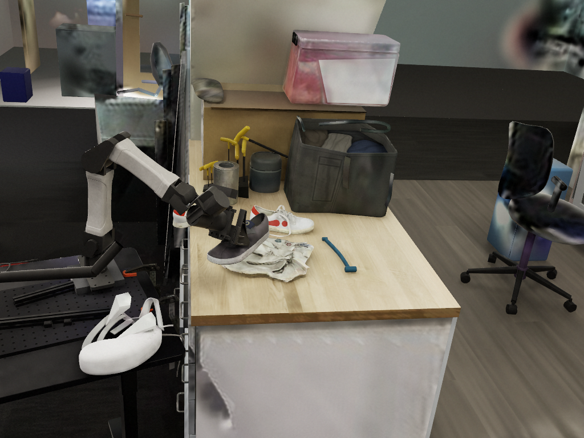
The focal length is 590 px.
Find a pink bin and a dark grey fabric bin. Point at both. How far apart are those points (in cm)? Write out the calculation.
Pink bin: at (328, 72), depth ≈ 250.2 cm
Dark grey fabric bin: at (350, 162), depth ≈ 213.0 cm
Offset in the image plane ≈ 42.3 cm
Depth offset = 250.2 - 213.0 = 37.2 cm
Distance = √(offset in the image plane² + depth offset²) = √(42.3² + 37.2²) = 56.3 cm
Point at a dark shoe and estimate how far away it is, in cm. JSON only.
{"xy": [219, 255], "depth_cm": 167.9}
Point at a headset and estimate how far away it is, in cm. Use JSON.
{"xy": [96, 362], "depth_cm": 141.0}
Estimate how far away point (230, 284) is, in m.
1.817
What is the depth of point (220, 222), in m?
1.642
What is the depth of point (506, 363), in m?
2.981
